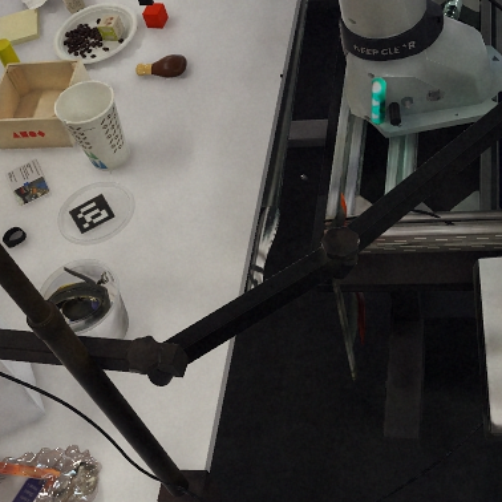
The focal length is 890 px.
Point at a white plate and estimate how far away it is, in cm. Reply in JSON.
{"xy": [125, 12], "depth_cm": 153.7}
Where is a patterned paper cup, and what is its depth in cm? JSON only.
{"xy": [90, 109], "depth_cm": 133.2}
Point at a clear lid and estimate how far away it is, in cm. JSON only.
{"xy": [88, 221], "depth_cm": 129.8}
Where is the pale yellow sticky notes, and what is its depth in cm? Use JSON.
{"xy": [16, 24], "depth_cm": 159.4}
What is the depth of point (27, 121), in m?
1.367
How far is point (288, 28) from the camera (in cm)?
143.7
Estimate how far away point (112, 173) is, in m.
1.346
